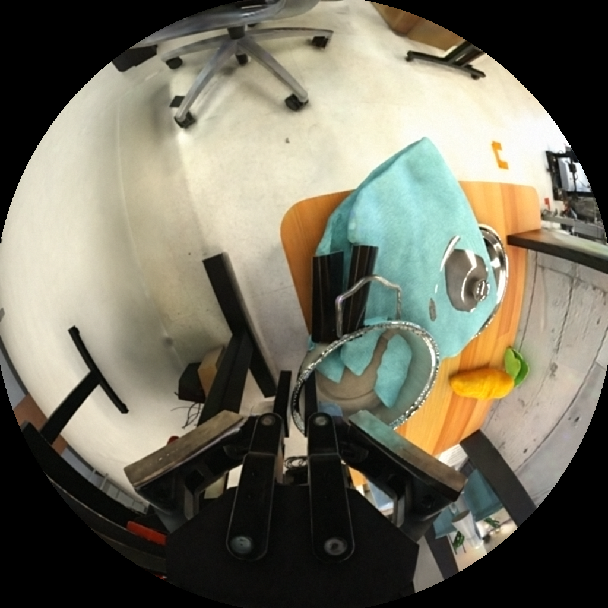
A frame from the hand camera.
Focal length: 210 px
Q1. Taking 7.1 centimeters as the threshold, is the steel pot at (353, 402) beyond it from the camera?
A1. Yes.

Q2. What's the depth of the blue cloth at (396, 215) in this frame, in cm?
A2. Approx. 9.5 centimeters.

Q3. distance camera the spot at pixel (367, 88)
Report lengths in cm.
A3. Approx. 47.4 centimeters.

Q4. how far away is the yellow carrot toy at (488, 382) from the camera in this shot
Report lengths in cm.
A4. Approx. 15.4 centimeters.

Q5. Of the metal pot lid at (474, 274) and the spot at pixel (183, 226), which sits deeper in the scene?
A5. The spot at pixel (183, 226).

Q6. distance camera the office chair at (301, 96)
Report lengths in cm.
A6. Approx. 41.5 centimeters.

